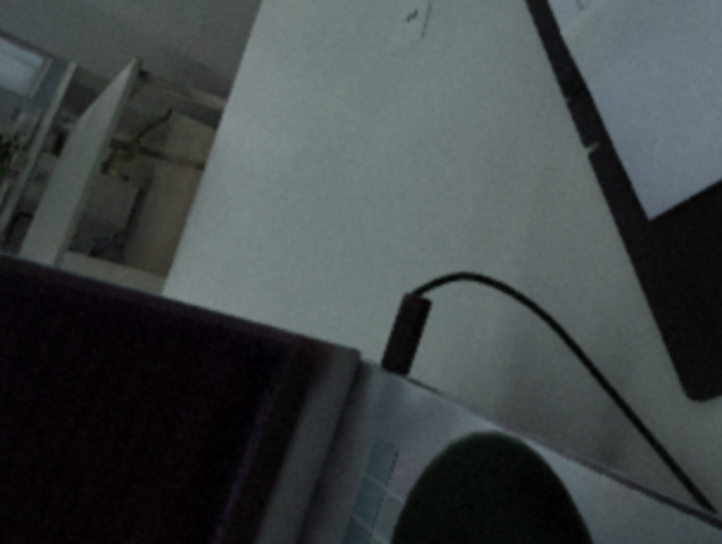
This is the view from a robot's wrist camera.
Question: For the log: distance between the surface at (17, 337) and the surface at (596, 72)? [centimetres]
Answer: 36.9 centimeters.

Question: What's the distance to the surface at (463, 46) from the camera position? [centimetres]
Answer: 52.7 centimeters.

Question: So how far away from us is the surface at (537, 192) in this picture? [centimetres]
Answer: 39.2 centimeters.

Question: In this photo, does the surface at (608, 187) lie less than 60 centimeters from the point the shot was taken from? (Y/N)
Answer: Y.

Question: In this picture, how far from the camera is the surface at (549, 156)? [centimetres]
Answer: 39.2 centimeters.

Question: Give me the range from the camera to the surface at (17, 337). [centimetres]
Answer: 21.7 centimeters.

